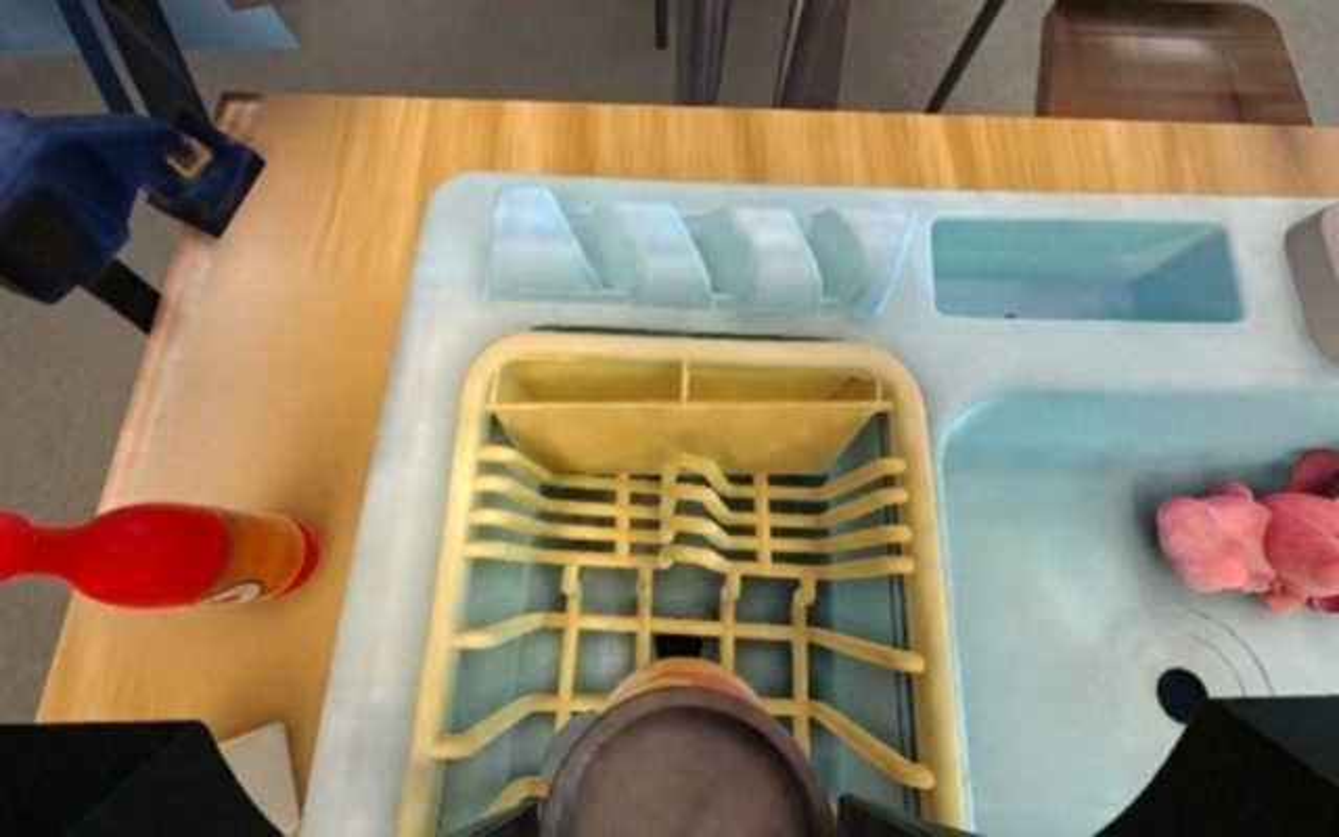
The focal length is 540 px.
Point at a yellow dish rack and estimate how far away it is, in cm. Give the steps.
Position in the image: (637, 409)
Endpoints: (435, 584), (943, 578)
Size in the image = √((943 - 435)² + (584 - 578)²) = 508 px
True size ≈ 12.8 cm
Depth = focal length · true size / size in the image = 540 · 12.8 / 508 = 13.6 cm
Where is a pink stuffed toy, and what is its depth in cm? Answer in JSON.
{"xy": [1241, 534], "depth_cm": 17.9}
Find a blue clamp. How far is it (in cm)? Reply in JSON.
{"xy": [44, 250], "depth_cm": 21.4}
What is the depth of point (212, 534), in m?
0.17
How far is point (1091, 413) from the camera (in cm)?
17.2
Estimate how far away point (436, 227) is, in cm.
17.2
